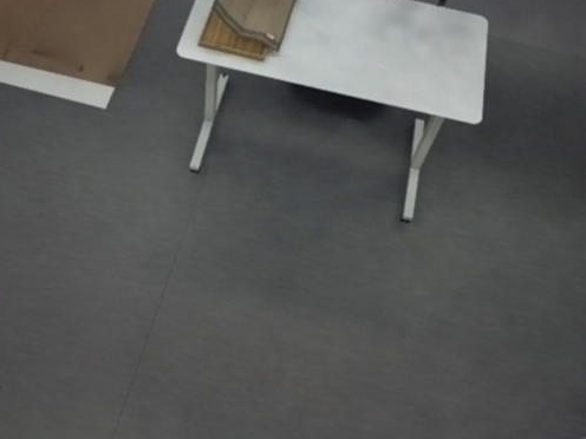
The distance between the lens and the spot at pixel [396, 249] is 3.37 m.
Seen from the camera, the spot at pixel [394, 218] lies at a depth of 3.45 m.
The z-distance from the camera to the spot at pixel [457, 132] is 3.77 m.
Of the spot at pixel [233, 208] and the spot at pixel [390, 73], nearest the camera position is the spot at pixel [390, 73].
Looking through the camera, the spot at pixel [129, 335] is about 2.99 m away.
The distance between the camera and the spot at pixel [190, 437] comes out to 2.83 m.
